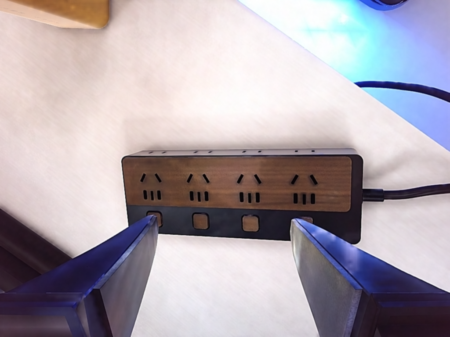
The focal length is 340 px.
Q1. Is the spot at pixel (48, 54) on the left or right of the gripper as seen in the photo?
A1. left

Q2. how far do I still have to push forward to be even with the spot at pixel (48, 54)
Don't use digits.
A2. one hundred ninety-eight millimetres

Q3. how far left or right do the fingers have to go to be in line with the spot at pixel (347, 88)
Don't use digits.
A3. right: ninety-four millimetres

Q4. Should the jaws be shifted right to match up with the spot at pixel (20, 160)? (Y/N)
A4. N

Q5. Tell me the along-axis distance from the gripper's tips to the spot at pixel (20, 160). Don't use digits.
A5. one hundred seventy-nine millimetres

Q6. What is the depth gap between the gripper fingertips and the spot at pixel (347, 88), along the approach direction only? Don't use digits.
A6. one hundred twenty-six millimetres

